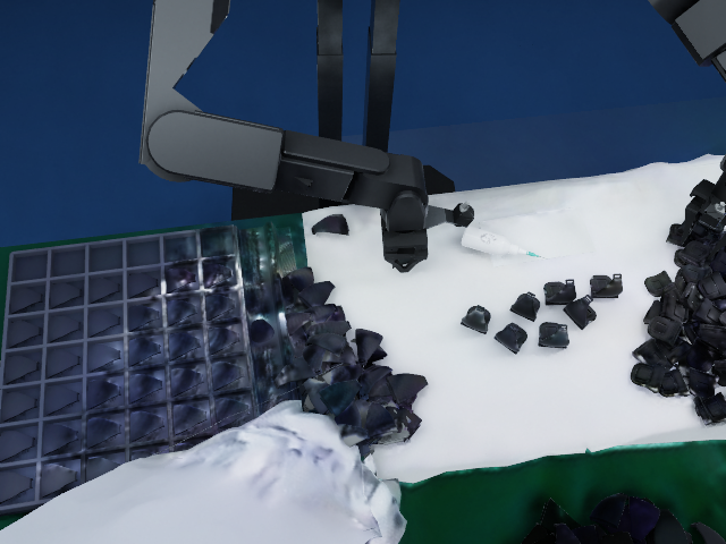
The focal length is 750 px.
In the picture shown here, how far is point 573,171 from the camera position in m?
2.410

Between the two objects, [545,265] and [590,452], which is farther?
[545,265]

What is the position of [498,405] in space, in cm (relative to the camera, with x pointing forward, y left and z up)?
(109.6, -19.9, -19.5)

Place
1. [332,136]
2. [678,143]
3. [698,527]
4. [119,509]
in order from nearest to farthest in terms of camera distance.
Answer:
[119,509] → [698,527] → [332,136] → [678,143]

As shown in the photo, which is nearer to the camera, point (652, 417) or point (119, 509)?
point (119, 509)

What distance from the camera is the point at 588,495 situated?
1.031m

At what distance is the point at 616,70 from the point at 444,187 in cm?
104.7

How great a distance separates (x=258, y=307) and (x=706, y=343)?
2.245 feet

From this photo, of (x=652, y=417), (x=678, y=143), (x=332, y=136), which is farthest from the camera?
(x=678, y=143)

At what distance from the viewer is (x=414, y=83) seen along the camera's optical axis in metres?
2.604

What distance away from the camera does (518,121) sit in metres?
2.520

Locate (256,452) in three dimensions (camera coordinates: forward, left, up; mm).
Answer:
(952, 135, -230)

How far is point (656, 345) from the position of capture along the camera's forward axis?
3.769ft

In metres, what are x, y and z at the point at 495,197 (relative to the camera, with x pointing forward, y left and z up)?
(1.305, -0.231, 0.130)

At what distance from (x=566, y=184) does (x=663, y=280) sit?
0.240 m

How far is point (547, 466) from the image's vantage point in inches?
41.38

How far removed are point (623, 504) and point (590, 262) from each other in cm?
40.7

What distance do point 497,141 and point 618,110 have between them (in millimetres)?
461

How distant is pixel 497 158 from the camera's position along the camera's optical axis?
2.430m

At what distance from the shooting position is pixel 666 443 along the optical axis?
3.528ft

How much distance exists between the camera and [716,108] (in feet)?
8.493

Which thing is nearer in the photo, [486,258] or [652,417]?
[652,417]

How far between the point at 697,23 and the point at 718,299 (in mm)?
429
